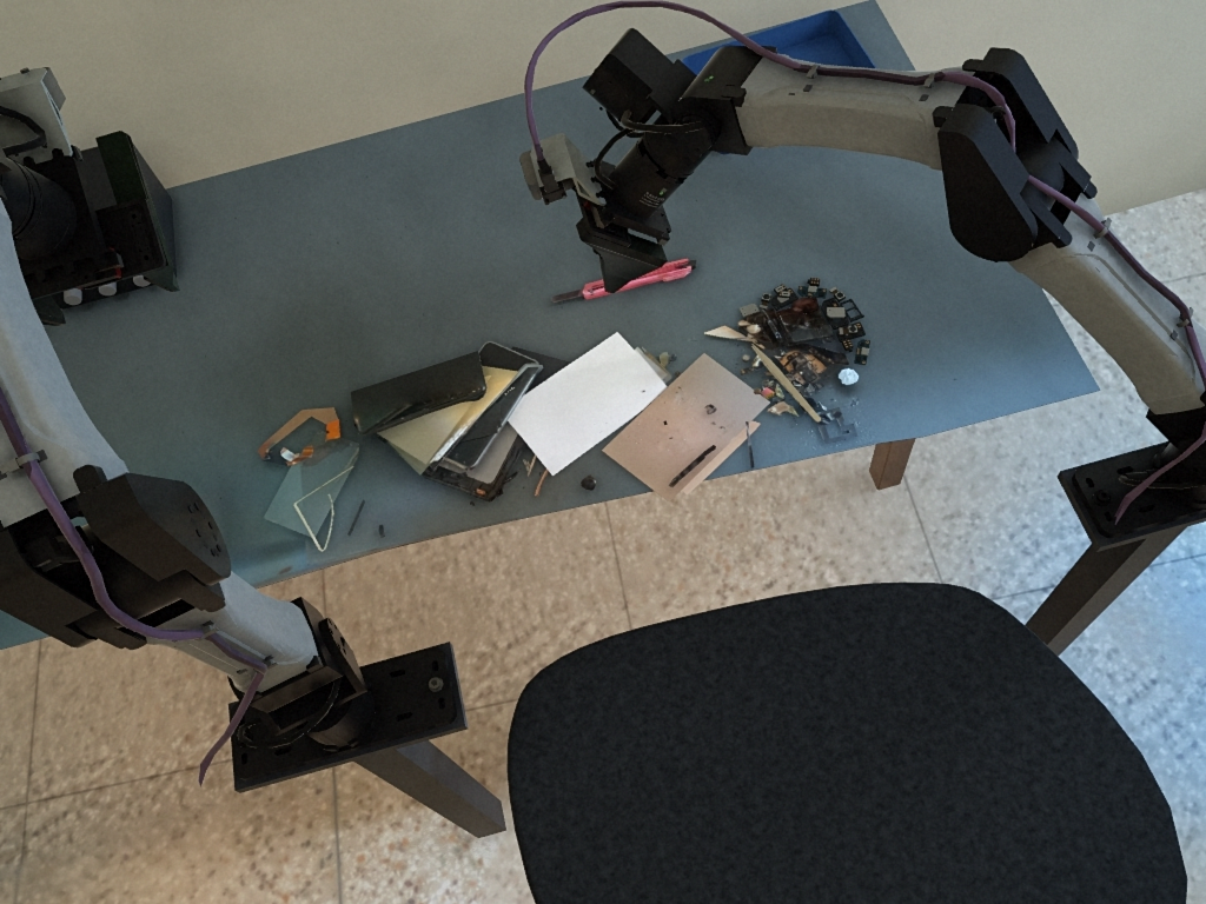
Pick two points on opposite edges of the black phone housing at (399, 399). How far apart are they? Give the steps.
Real span ~ 13.9 cm
Edge pixels: (353, 415), (483, 373)
Span in the image = sqrt((483 - 353)**2 + (415 - 373)**2) = 137 px
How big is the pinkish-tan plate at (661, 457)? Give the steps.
Real span ~ 15.0 cm
Edge pixels: (638, 478), (741, 380)
Span in the image = sqrt((741 - 638)**2 + (478 - 380)**2) = 142 px
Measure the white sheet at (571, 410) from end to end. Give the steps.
Real span ~ 16.2 cm
Edge pixels: (527, 443), (650, 354)
Span in the image = sqrt((650 - 527)**2 + (443 - 354)**2) = 152 px
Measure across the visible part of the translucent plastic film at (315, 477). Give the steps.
Real span ~ 10.7 cm
Edge pixels: (288, 528), (337, 437)
Span in the image = sqrt((337 - 288)**2 + (528 - 437)**2) = 103 px
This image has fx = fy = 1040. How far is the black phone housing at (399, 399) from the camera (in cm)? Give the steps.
Distance = focal length * real span / span in the image = 1040 * 13.9 / 137 = 105.5 cm
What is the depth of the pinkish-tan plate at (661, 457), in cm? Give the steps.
Distance = focal length * real span / span in the image = 1040 * 15.0 / 142 = 109.9 cm
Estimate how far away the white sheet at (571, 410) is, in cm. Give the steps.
Distance = focal length * real span / span in the image = 1040 * 16.2 / 152 = 110.8 cm
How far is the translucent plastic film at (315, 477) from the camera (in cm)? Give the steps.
Distance = focal length * real span / span in the image = 1040 * 10.7 / 103 = 108.0 cm
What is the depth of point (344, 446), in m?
1.07
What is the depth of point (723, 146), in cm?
88.0
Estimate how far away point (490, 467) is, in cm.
103.4
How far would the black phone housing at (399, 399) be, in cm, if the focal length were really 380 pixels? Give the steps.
Distance = focal length * real span / span in the image = 380 * 13.9 / 137 = 38.6 cm
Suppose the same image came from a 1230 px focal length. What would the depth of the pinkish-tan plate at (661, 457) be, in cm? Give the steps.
Distance = focal length * real span / span in the image = 1230 * 15.0 / 142 = 129.9 cm
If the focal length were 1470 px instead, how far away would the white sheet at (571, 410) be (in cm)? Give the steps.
Distance = focal length * real span / span in the image = 1470 * 16.2 / 152 = 156.7 cm
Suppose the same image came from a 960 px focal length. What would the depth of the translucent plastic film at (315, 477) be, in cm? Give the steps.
Distance = focal length * real span / span in the image = 960 * 10.7 / 103 = 99.7 cm
